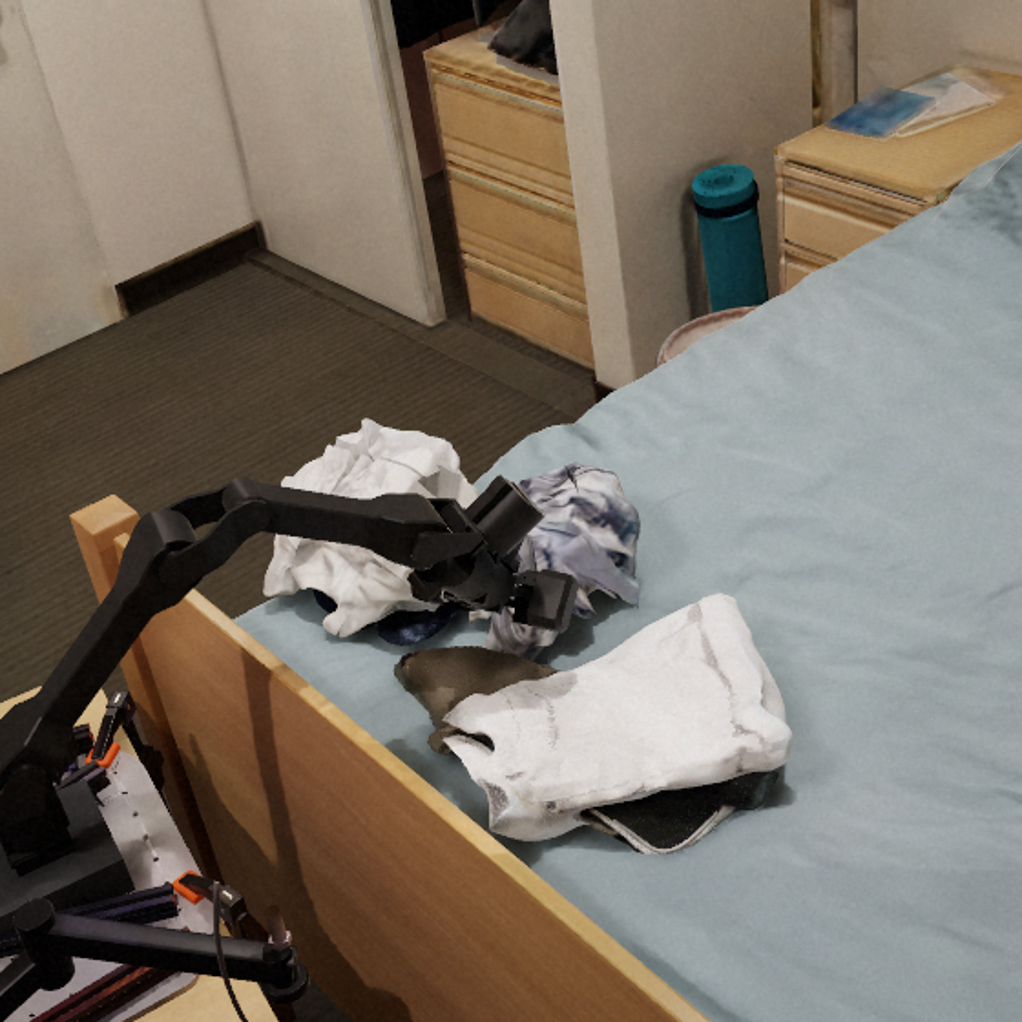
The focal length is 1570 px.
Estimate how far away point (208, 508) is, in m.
1.517
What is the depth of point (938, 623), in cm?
176.8
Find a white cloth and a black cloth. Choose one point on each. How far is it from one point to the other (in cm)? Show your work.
White cloth: at (641, 721), depth ≈ 163.6 cm
Black cloth: at (650, 831), depth ≈ 157.0 cm
Gap in the image plane ≈ 10.1 cm
Depth gap = 163.6 − 157.0 = 6.6 cm
Total distance = √(gap in the image plane² + depth gap²) = √(10.1² + 6.6²) = 12.1 cm
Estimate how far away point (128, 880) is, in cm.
159.7
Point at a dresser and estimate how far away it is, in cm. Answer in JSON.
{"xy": [546, 137], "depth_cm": 353.7}
